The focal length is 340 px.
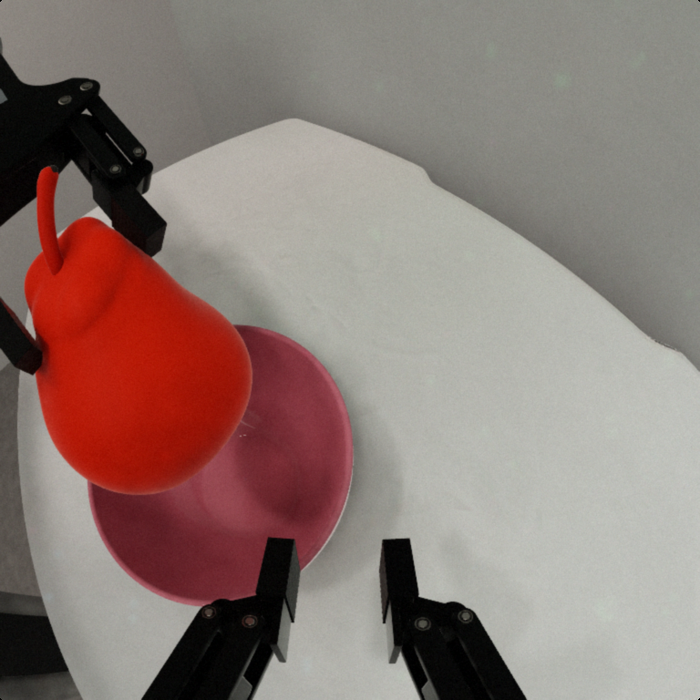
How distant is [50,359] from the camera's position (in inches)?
2.63

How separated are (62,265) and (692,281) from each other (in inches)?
15.77

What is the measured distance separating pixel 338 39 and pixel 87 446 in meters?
0.594

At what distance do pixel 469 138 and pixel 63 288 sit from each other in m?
0.413

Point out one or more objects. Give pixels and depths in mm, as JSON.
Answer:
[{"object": "red fruit", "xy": [143, 384], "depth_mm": 74}]

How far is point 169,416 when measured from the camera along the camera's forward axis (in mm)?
79

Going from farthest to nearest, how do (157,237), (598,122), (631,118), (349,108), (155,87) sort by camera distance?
(155,87) > (349,108) > (598,122) > (631,118) > (157,237)

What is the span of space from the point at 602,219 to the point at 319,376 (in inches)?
11.99

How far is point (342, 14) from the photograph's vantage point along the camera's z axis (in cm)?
32.7

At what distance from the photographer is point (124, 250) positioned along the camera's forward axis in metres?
0.076

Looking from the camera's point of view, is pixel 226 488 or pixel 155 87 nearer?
pixel 226 488

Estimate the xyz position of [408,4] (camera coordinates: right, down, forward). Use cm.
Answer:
(6.9, -40.7, 24.8)

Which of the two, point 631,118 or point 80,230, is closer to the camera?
point 80,230

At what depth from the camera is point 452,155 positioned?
36.9cm

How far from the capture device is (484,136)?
311mm

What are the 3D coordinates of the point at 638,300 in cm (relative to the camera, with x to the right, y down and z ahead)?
(28.9, -5.0, 25.2)

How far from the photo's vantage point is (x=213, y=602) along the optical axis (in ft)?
0.214

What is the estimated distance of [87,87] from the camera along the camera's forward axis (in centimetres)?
6.8
